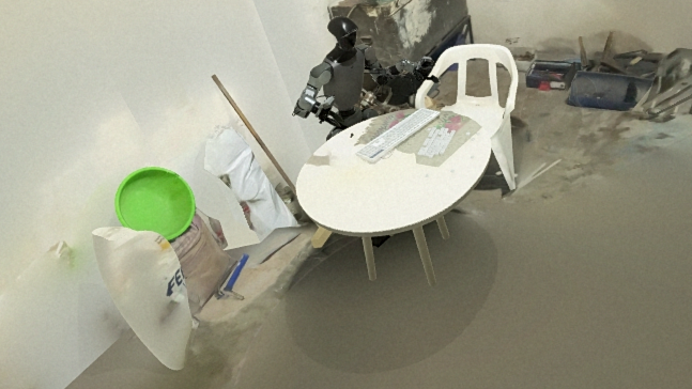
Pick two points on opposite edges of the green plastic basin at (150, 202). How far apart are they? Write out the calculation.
True size ≈ 39.3 cm
Edge pixels: (117, 190), (194, 212)
Size in the image = √((194 − 117)² + (212 − 190)²) = 80 px
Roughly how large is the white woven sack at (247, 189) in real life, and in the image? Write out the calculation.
True size ≈ 63.5 cm
Edge pixels: (208, 138), (276, 227)
Size in the image = √((276 − 208)² + (227 − 138)²) = 112 px
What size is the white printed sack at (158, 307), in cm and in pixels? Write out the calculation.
True size ≈ 74.4 cm
Edge pixels: (118, 226), (186, 361)
Size in the image = √((186 − 118)² + (361 − 226)²) = 151 px
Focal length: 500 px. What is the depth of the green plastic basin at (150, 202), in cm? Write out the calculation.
Distance = focal length × true size / size in the image = 500 × 39.3 / 80 = 245.6 cm
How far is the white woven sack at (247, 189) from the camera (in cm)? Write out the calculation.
Distance = focal length × true size / size in the image = 500 × 63.5 / 112 = 283.5 cm
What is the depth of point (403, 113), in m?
2.515
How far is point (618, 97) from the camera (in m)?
3.356
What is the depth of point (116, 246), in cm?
221.1
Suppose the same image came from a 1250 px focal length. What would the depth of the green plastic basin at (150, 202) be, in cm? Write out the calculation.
Distance = focal length × true size / size in the image = 1250 × 39.3 / 80 = 614.1 cm
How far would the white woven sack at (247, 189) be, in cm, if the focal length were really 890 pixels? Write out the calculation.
Distance = focal length × true size / size in the image = 890 × 63.5 / 112 = 504.6 cm
